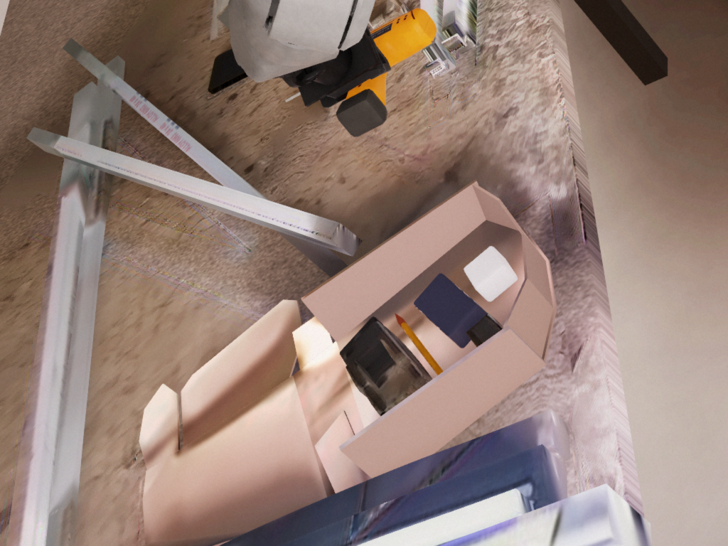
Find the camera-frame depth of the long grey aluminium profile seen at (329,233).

About 1.78 m

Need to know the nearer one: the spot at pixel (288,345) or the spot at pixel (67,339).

The spot at pixel (288,345)

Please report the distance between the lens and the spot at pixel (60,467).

About 2.01 m

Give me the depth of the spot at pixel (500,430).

About 1.48 m

